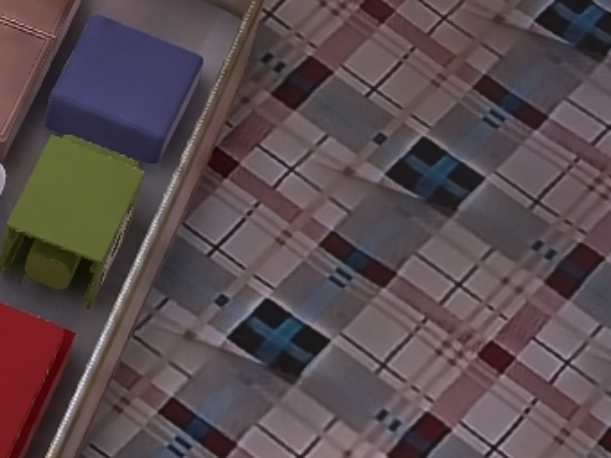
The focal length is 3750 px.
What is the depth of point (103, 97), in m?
1.206
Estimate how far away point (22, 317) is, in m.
1.148
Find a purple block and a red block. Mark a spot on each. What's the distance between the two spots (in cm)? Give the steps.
Purple block: at (121, 67), depth ≈ 121.4 cm
Red block: at (6, 374), depth ≈ 113.5 cm
Offset in the image plane ≈ 10.1 cm
Depth offset = 121.4 - 113.5 = 7.9 cm
Total distance = √(offset in the image plane² + depth offset²) = √(10.1² + 7.9²) = 12.8 cm
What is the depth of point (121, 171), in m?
1.175
